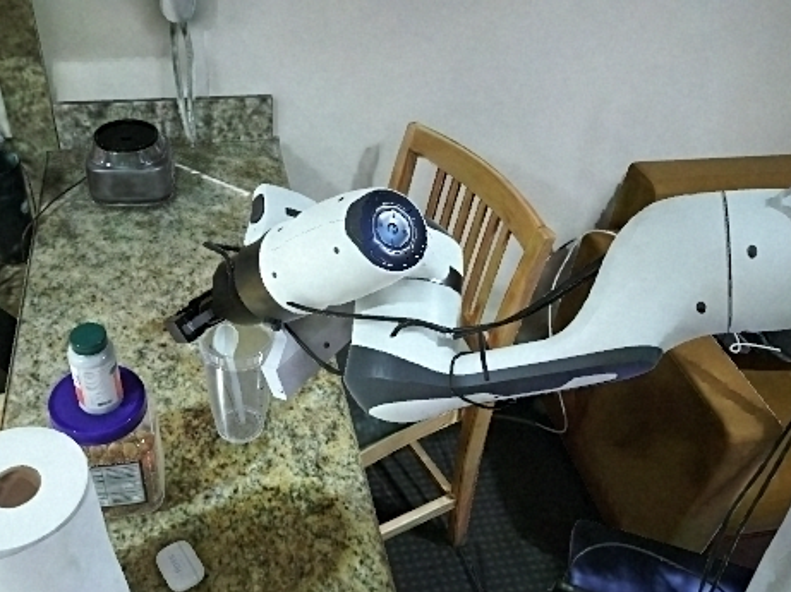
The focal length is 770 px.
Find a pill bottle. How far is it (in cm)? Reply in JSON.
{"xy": [102, 378], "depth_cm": 85.7}
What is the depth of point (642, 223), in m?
0.593
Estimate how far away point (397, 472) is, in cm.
225.4
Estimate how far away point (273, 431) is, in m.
1.108
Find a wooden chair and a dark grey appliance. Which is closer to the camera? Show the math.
Wooden chair: at (412, 146), depth ≈ 169.2 cm
Dark grey appliance: at (141, 160), depth ≈ 146.3 cm
Comparison: 146.3 < 169.2
Closer to the camera: dark grey appliance
